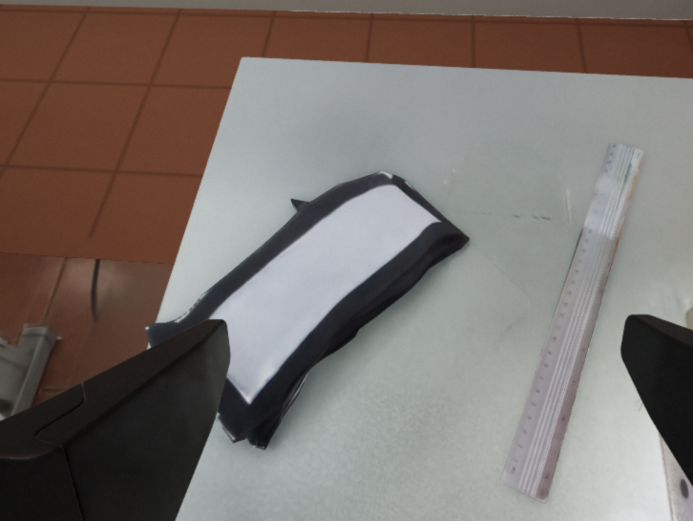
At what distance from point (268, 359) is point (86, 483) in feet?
0.912

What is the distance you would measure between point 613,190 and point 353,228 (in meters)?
0.228

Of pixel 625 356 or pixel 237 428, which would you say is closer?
pixel 625 356

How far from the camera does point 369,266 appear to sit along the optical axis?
0.364 metres

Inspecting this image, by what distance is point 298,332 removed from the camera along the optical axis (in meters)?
0.345

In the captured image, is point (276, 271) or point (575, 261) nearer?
point (276, 271)

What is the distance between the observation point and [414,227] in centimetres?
39.2

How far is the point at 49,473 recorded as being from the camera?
60 millimetres

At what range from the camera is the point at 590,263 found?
0.396 m

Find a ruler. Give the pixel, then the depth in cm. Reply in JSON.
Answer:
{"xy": [619, 171], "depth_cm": 43.1}

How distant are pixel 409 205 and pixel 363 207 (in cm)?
4.1

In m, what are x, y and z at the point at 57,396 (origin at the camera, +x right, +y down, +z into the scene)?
(-0.042, 0.020, 0.076)

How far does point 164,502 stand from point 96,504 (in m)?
0.019

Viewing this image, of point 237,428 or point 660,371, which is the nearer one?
point 660,371

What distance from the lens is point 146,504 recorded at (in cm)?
8.1

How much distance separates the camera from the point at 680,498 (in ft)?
1.058

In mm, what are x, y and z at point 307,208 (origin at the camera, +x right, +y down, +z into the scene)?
(-31, -42, 411)

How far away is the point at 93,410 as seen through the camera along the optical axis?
0.233 ft
